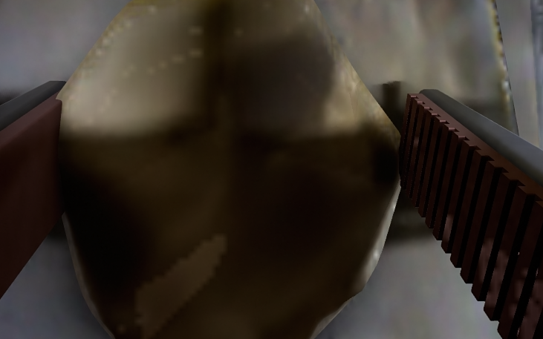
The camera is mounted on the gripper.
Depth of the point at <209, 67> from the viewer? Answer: 89 mm
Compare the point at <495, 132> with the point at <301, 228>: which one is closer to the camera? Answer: The point at <495, 132>
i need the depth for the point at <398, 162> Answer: 104 mm
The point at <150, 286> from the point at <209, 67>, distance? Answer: 43 mm
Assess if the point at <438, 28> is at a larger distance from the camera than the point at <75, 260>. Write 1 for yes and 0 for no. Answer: 1
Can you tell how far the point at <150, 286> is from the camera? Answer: 90 mm
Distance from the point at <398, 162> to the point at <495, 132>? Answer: 30 mm
